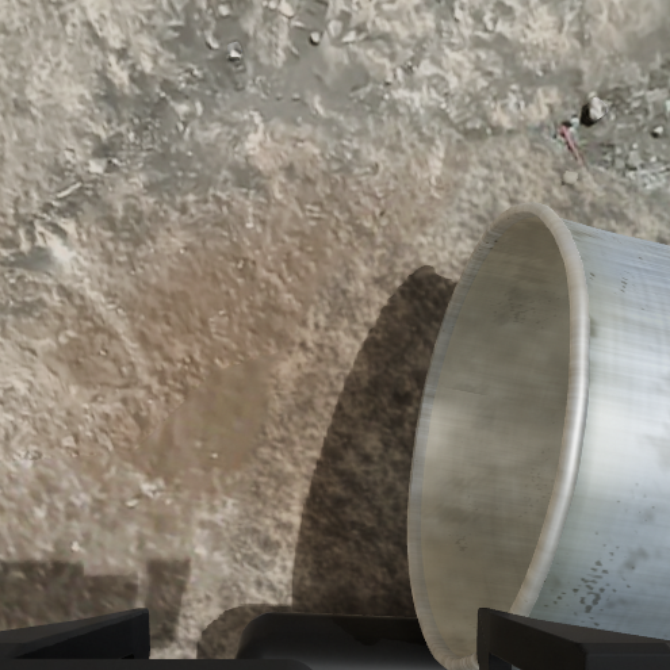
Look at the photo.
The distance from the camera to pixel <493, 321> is 506 millimetres.
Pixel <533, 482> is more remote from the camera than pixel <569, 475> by 245 millimetres.
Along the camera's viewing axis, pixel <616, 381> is 293 millimetres out.
